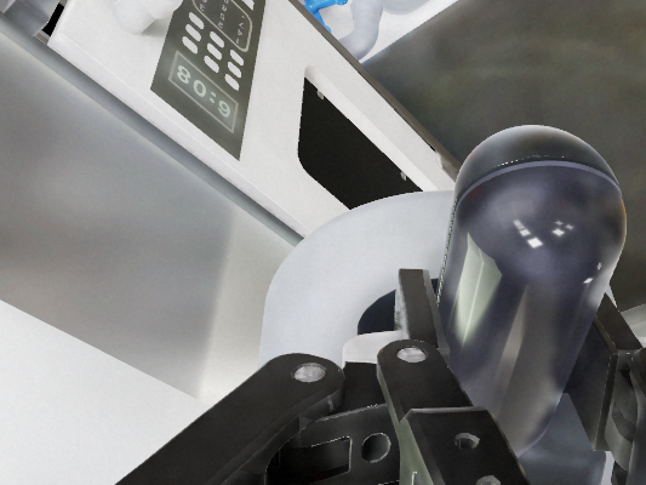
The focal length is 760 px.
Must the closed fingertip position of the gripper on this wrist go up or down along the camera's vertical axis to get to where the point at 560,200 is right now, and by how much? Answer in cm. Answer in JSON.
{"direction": "up", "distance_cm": 2.1}

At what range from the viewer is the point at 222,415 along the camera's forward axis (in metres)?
0.108

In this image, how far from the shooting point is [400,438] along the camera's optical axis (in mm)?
106

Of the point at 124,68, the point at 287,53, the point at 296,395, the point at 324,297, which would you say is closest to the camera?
the point at 296,395

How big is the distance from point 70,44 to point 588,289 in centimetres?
21.3

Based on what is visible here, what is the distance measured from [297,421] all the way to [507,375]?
4.5 cm

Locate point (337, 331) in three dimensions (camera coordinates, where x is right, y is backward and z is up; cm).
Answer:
(0.4, -20.1, -2.4)

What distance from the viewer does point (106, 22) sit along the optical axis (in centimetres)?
28.6

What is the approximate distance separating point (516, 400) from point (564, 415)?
0.031 meters

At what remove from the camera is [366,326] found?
0.624ft

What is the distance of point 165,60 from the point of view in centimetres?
30.6

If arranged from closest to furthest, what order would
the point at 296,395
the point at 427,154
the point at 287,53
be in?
the point at 296,395, the point at 287,53, the point at 427,154

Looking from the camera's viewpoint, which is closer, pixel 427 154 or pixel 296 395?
pixel 296 395

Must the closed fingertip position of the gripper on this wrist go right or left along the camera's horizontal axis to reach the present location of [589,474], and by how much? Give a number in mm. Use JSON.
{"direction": "right", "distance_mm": 20}

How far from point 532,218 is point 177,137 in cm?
20.9

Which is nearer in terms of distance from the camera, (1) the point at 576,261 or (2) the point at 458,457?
(2) the point at 458,457

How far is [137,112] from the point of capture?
29.0 centimetres

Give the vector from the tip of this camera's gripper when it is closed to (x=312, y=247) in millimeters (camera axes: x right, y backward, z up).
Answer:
(-41, -61, 13)

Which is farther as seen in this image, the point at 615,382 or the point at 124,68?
the point at 124,68

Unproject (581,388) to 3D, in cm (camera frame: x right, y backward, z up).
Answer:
(5.1, -14.9, -2.9)

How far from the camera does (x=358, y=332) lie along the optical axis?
19.2cm

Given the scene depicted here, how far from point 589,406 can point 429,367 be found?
0.139 feet

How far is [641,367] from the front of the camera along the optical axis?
0.120 m

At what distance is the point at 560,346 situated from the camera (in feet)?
0.425

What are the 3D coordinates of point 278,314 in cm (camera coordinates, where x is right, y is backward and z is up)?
(-1.4, -23.0, -2.2)

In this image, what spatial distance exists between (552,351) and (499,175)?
0.108ft

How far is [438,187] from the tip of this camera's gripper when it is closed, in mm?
312
